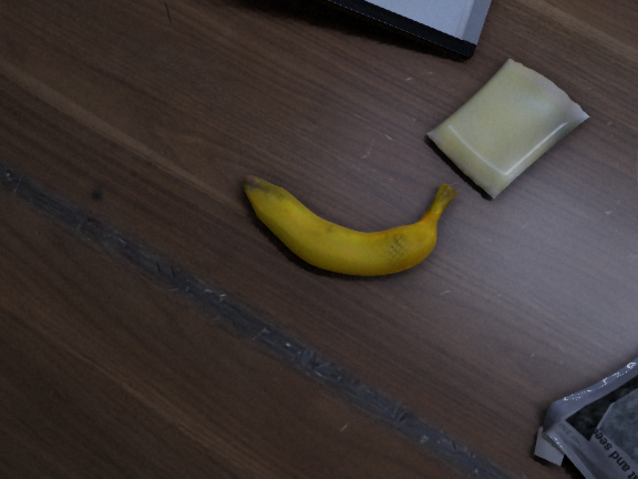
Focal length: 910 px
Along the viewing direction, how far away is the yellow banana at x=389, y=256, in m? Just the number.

0.706

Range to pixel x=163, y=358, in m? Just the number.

0.744

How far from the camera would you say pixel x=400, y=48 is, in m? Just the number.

0.771

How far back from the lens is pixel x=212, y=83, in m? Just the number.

0.784

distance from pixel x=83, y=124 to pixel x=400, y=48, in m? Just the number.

0.280

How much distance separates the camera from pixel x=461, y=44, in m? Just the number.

0.750

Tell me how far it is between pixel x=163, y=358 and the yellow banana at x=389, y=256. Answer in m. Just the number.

0.203

